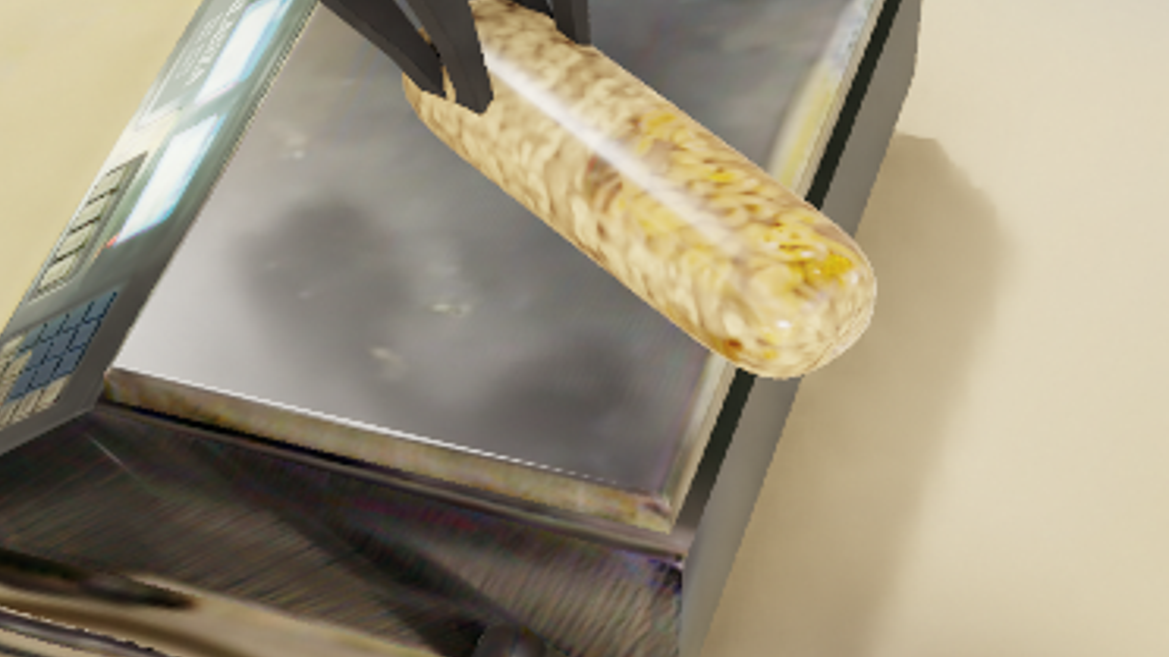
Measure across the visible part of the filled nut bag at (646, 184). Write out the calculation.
Real size ≈ 4.8 cm
Edge pixels: (592, 257), (694, 121)
Size in pixels = √((694 − 592)² + (257 − 121)²) = 170 px
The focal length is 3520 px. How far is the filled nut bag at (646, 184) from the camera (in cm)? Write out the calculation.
Depth = focal length × real size ÷ size in pixels = 3520 × 4.8 ÷ 170 = 99.4 cm
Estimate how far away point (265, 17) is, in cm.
121.2
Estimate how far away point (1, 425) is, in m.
1.095
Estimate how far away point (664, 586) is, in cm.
101.4
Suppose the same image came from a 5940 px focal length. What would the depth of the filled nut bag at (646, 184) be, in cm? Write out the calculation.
Depth = focal length × real size ÷ size in pixels = 5940 × 4.8 ÷ 170 = 167.7 cm
